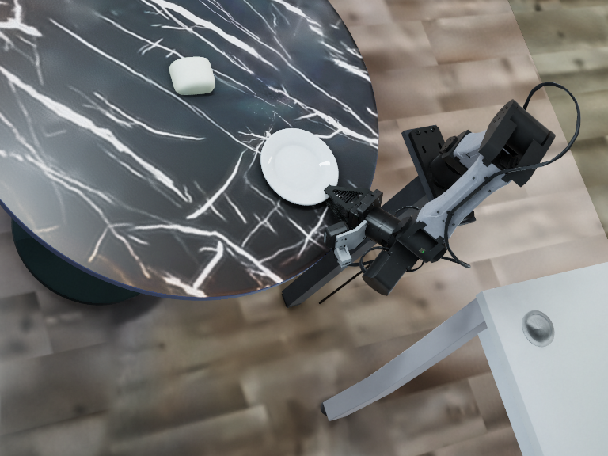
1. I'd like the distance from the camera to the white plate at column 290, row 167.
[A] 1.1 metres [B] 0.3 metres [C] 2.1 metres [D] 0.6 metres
C
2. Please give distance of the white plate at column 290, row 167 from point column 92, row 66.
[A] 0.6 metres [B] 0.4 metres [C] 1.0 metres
B
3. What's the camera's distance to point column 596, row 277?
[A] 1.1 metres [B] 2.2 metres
B
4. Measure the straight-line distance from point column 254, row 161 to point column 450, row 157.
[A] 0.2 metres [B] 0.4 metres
B
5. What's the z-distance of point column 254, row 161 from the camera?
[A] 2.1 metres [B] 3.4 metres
A
